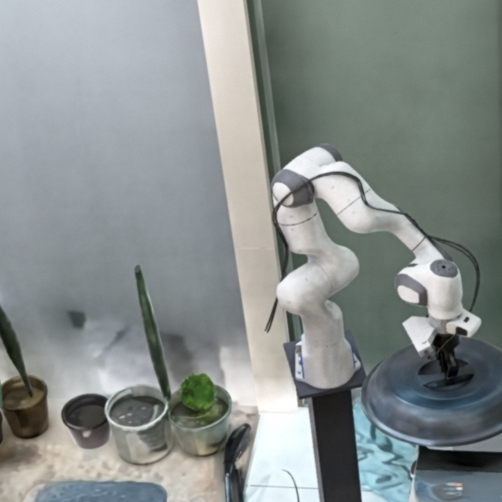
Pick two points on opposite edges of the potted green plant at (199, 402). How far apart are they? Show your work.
True span ≈ 30.1 cm
Edge pixels: (192, 455), (204, 373)
Apparent span = √((204 - 192)² + (455 - 373)²) = 83 px
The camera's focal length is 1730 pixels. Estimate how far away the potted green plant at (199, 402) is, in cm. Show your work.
Depth = focal length · true span / apparent span = 1730 · 30.1 / 83 = 627.4 cm
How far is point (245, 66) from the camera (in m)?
5.185
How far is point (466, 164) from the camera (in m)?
5.488
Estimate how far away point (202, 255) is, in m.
5.771
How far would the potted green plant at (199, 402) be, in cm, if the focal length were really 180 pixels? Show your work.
Depth = focal length · true span / apparent span = 180 · 30.1 / 83 = 65.3 cm
